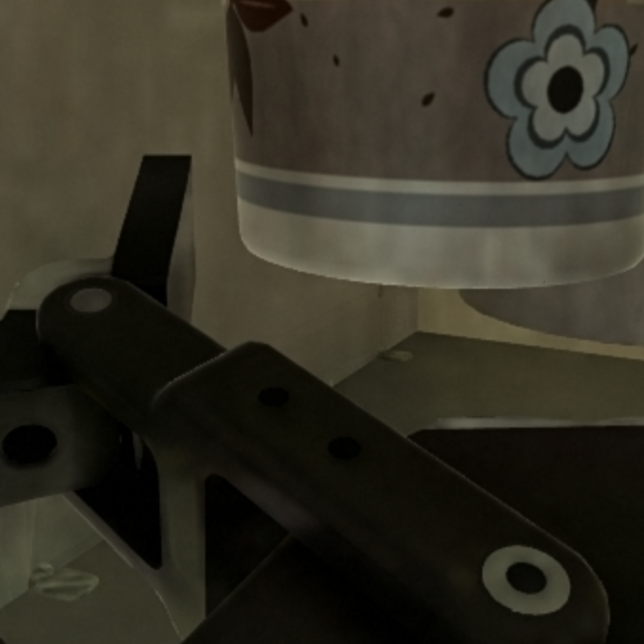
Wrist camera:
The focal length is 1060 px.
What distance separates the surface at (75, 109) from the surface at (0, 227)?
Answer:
3.3 cm
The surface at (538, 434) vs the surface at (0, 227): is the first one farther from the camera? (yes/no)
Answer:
no
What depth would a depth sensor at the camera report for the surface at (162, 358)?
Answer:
The depth is 10.4 cm.
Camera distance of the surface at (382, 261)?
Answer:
The surface at (382, 261) sits about 15.4 cm away.
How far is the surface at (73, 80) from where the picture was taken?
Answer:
About 22.6 cm from the camera.
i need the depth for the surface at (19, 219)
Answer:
21.7 cm or so.
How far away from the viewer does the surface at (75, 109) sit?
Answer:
About 22.8 cm from the camera.
